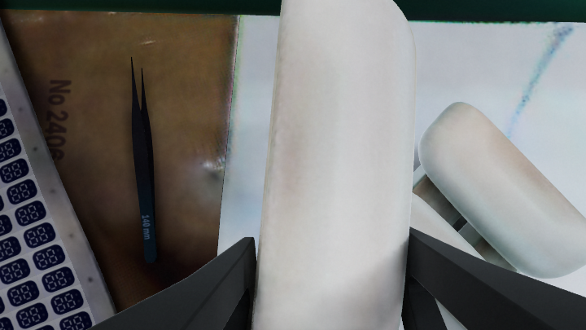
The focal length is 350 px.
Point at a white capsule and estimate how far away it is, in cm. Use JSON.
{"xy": [352, 148], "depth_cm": 7.9}
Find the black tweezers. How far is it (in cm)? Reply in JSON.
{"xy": [144, 183], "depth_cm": 23.5}
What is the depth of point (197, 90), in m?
0.25
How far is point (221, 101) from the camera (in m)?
0.25
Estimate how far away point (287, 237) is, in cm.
7.5
